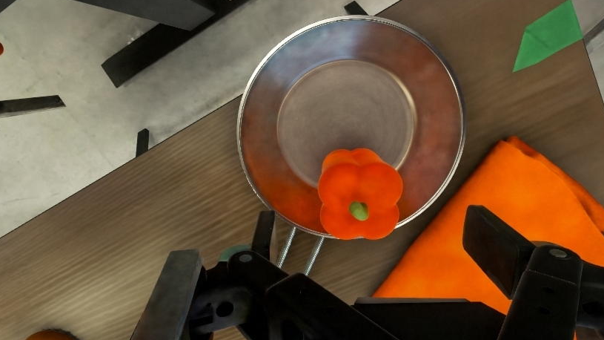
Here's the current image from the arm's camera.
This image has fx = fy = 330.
[request] Am I right that the orange bell pepper at x=359, y=188 is closer to the camera than the spot at x=134, y=187, or not?
[reply] yes
[request] Checking: how far is the spot at x=136, y=62 from my camera right now?
[reply] 0.836 meters
[request] How much extra distance from the camera does the spot at x=28, y=188 have compared with the spot at x=591, y=231?
[reply] 0.770 meters
[request] Quick one: depth of the spot at x=536, y=64?
[reply] 0.215 meters
[request] What depth would a depth sensor at the camera report for the spot at x=458, y=35?
[reply] 0.209 meters
[request] Estimate how far from the lens the spot at x=514, y=164 is.
[reply] 0.213 meters
